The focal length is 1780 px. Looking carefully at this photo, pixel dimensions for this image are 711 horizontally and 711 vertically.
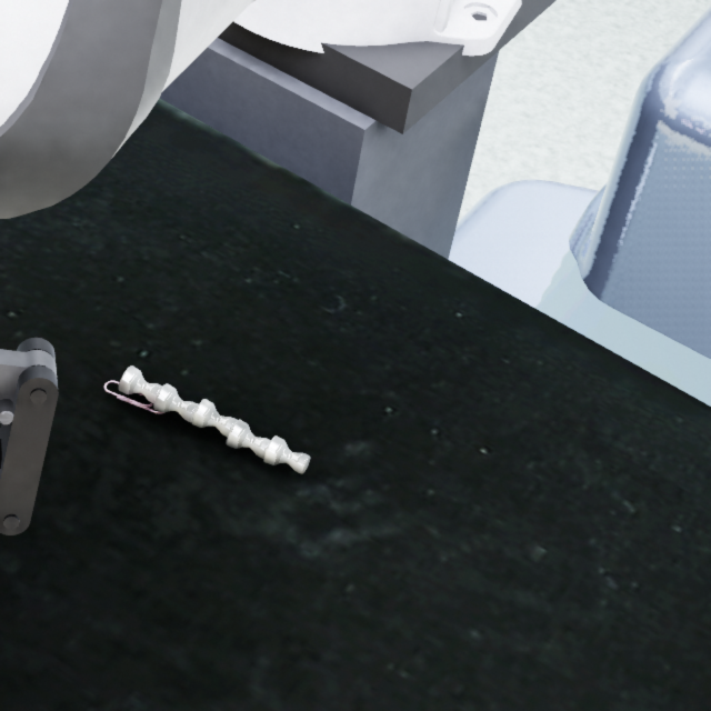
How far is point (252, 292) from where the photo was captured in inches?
29.30

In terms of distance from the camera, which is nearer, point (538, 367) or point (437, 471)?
point (437, 471)

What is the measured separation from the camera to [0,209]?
364mm

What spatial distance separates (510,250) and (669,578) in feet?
2.606

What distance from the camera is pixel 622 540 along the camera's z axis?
0.678 metres

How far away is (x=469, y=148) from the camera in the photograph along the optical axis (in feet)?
3.225

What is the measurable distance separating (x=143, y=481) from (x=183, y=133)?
0.685 feet

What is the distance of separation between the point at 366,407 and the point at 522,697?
14.2 cm

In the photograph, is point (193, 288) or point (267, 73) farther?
point (267, 73)

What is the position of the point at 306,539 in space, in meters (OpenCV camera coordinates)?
(-0.018, 0.068, 0.656)

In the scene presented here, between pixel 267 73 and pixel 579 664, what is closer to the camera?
pixel 579 664

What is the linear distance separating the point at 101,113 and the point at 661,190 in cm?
61.3

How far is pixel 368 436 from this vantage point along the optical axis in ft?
2.286

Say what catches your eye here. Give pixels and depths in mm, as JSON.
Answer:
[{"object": "bulging rod", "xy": [132, 384], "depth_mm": 682}]

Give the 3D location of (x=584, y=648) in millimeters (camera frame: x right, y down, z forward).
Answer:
(82, 105, 639)

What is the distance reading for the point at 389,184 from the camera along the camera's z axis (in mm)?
901

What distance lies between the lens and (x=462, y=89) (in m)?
0.926

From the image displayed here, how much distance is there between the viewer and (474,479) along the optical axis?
689 millimetres
